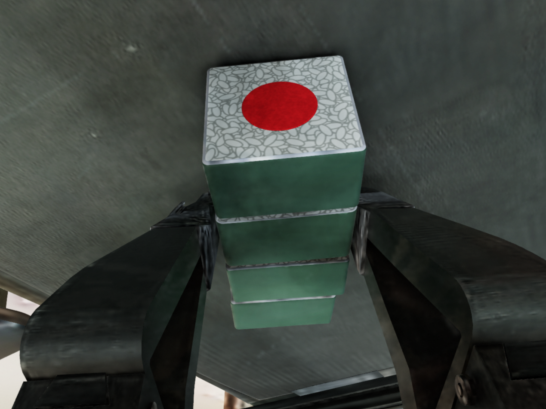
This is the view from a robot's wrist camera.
> Is the spot at 100,355 less than 9.9 centimetres out from the lens?
Yes
> Nearer to camera: the spot at 450,346, or the spot at 352,302?
The spot at 450,346
> Distance between the spot at 352,302 and the spot at 215,137 please
(in cm)
16.2 centimetres
> How far would I have to move to get from the spot at 470,230 to the spot at 248,241 in a straight line? (in cm)
5.6 centimetres
